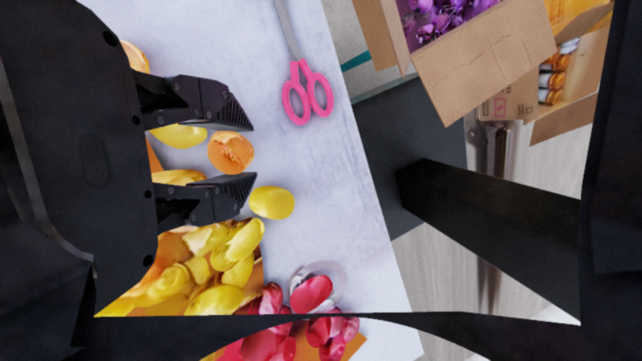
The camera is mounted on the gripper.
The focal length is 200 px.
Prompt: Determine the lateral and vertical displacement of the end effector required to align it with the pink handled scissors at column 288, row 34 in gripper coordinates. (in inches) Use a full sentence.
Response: The gripper should go 1.7 in to the right and 4.7 in up.

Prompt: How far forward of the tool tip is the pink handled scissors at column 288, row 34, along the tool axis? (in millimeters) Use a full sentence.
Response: Only counting the approach direction, the pink handled scissors at column 288, row 34 is forward of the fingertip plane by 29 mm.

